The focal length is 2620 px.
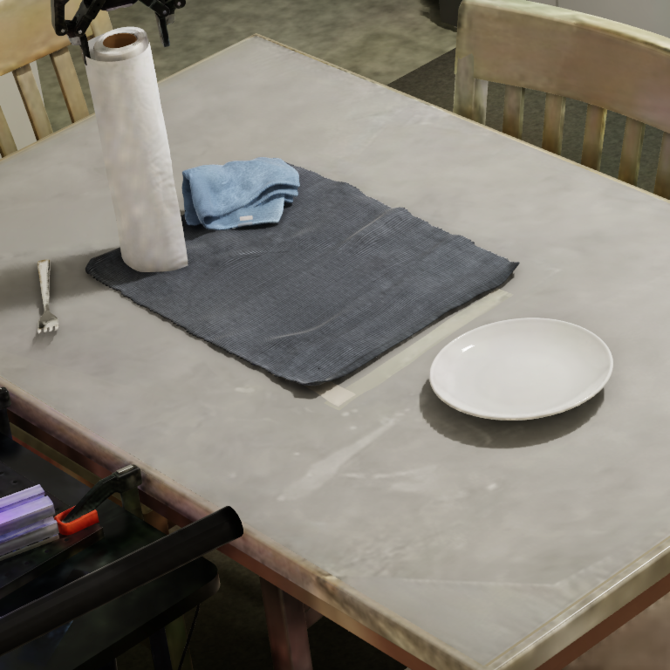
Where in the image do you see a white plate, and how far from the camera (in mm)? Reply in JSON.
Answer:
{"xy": [564, 372], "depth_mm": 2812}

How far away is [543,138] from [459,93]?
131 millimetres

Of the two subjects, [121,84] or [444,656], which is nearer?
[444,656]

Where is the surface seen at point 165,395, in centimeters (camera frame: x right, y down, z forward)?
(-18.7, 6.7, 288.1)

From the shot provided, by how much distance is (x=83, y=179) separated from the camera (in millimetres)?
3321

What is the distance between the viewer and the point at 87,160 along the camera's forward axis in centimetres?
336.3

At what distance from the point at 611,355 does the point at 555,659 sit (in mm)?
390

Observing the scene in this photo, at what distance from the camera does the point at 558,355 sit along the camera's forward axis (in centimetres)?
284.2

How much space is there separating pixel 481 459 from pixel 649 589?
0.733 ft

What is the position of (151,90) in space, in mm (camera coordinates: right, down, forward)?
(-210, -280, 2988)

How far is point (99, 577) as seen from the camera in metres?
2.254

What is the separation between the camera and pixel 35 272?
10.292 ft

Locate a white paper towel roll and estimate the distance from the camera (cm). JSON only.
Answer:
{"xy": [125, 101], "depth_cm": 297.9}

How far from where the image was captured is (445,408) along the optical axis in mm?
2800

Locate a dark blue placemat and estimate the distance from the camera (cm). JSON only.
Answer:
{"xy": [340, 242], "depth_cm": 311.2}

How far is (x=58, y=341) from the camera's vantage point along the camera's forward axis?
3000mm

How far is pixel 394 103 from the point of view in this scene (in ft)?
11.159

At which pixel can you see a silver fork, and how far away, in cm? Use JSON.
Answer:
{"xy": [43, 265], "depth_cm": 313.6}

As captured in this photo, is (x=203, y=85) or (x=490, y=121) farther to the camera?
(x=490, y=121)

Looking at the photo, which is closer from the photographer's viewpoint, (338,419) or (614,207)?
(338,419)

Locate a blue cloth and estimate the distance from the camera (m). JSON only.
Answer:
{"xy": [220, 205], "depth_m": 3.168}

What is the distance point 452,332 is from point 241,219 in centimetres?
36.6
